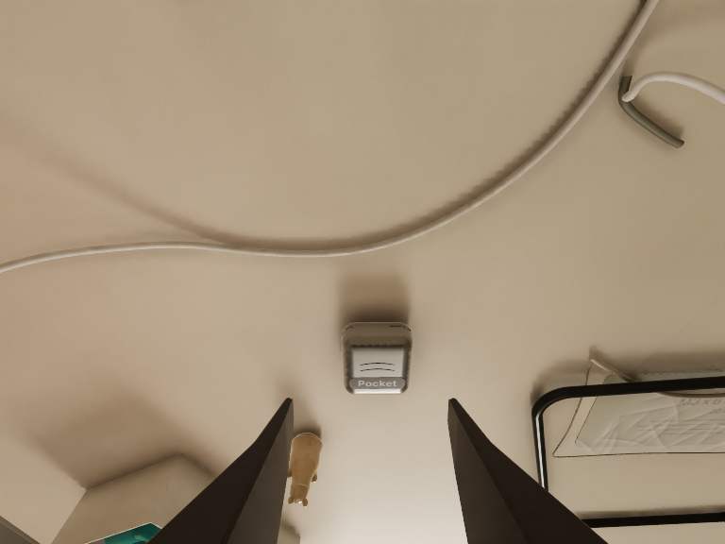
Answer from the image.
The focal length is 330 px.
1. Guess how far the spot at pixel [481, 436] is from the lens. In millimeters, please. Write numbers in words.
One hundred fifteen millimetres
2. Depth of the beige bear figurine near [305, 457] from the viewer, in millimeters? Write numbers in words.
Two hundred thirty-two millimetres
3. Out of the white cable near [506, 182] and the grey case near [374, 366], which is closer in?
The white cable
4. Where along the depth axis is the spot at pixel [512, 542], counting from the camera, in millimeters? Write numbers in words.
Eighty-six millimetres
5. Which is farther away in this picture, the spot at pixel [625, 90] or the spot at pixel [692, 372]?
The spot at pixel [692, 372]
